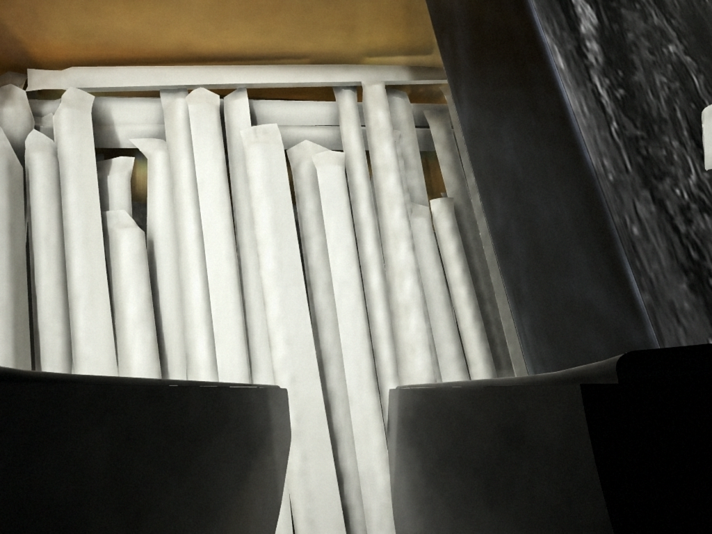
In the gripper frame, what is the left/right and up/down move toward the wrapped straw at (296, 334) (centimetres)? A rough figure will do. 2cm to the left, 5cm down
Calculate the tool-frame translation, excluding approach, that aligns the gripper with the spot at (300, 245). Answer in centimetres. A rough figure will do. 2cm to the left, 4cm down
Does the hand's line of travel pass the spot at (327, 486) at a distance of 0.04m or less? No
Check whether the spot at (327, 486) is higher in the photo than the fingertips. No
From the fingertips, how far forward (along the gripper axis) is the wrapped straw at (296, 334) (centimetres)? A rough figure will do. 9cm
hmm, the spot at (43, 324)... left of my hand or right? Left
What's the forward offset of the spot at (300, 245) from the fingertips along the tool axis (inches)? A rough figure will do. 6in
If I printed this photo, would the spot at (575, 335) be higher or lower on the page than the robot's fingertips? Higher
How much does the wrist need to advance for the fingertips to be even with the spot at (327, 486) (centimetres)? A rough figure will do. 6cm
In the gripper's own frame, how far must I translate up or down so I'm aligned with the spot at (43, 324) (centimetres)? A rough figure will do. 4cm down
